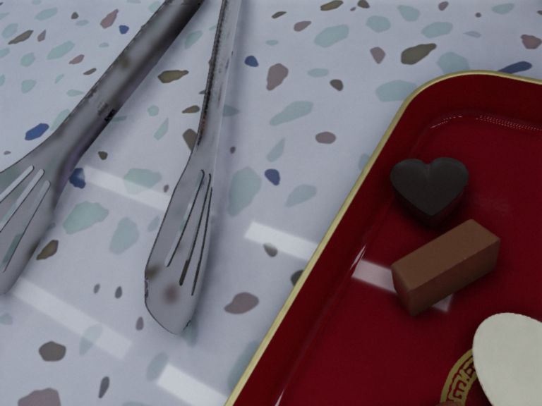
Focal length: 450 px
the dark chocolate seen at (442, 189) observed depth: 166mm
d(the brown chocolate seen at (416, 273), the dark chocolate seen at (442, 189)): 40mm
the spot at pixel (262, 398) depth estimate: 147mm
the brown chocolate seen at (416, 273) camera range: 144mm
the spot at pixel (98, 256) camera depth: 208mm
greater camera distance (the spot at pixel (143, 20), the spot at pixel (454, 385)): the spot at pixel (143, 20)
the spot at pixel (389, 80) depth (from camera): 223mm
